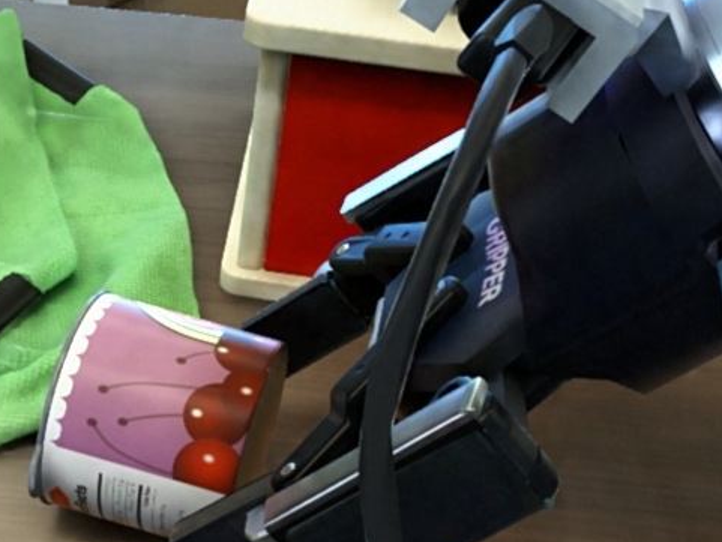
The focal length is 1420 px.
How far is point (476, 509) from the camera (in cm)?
30.8
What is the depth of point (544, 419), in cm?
48.7
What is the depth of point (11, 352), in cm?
47.8
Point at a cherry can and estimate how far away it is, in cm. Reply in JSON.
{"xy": [155, 377], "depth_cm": 39.0}
